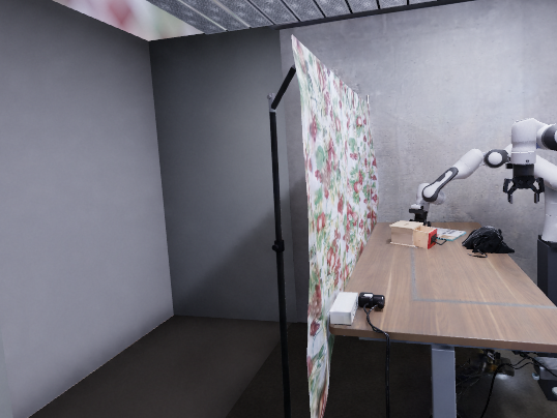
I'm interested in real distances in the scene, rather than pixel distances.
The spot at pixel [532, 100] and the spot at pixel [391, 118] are 0.95 m apart.
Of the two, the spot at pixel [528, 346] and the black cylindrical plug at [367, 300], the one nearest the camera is the spot at pixel [528, 346].
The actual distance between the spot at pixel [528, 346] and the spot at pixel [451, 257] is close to 0.71 m.
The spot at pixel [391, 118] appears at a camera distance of 2.16 m.
